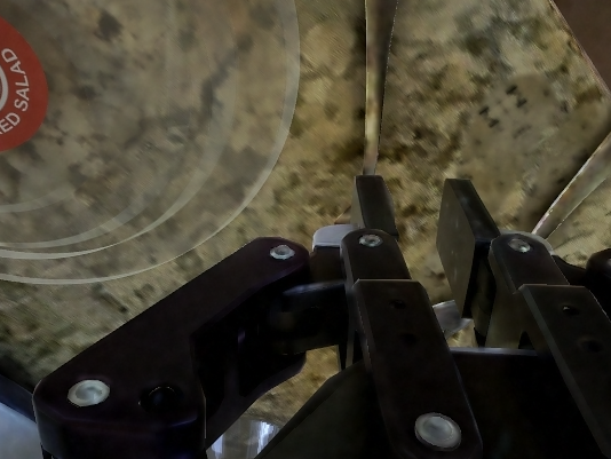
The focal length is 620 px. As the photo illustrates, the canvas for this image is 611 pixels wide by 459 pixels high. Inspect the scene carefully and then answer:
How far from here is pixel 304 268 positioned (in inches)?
4.70

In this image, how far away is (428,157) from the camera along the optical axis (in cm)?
26.4

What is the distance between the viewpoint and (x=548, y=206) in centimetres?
28.0

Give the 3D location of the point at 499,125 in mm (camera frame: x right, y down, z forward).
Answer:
(81, -43, 256)

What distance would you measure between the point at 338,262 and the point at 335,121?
0.437 ft

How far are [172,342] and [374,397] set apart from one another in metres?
0.032

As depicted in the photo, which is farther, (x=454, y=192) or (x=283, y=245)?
(x=454, y=192)

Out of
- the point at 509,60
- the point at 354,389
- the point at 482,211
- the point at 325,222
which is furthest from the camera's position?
the point at 325,222

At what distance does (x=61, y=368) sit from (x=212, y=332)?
23 mm

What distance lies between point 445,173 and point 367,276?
0.166 meters

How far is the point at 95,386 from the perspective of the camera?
0.085 m

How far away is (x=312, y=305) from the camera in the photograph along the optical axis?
0.123 m

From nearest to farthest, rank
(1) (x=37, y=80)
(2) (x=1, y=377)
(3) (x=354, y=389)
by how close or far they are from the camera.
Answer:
(3) (x=354, y=389) → (1) (x=37, y=80) → (2) (x=1, y=377)

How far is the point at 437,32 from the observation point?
232 mm

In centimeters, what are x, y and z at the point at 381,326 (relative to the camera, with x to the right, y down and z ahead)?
(1.1, 1.5, 9.3)

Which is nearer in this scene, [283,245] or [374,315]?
[374,315]

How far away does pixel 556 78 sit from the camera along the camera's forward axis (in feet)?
0.801

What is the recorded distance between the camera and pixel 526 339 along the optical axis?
0.106m

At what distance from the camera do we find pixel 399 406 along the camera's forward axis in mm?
78

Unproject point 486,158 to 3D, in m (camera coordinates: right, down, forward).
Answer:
(0.078, -0.030, 0.265)

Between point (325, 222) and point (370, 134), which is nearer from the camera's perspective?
point (370, 134)

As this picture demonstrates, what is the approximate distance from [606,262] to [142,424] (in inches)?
3.71

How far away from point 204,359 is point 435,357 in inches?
1.49
